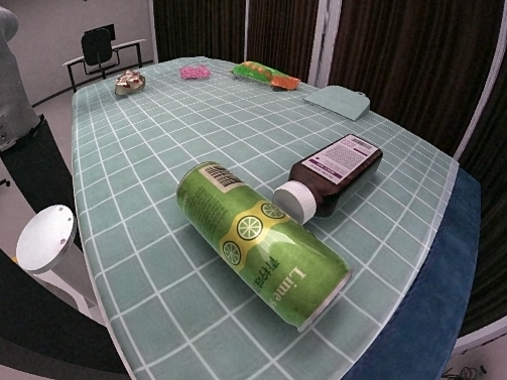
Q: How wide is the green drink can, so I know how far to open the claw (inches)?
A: It measures about 2 in.
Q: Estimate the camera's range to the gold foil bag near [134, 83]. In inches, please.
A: Somewhere near 19 in.
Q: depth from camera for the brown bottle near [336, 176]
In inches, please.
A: It's about 8 in away.
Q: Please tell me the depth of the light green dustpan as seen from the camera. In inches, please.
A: Its depth is about 17 in.
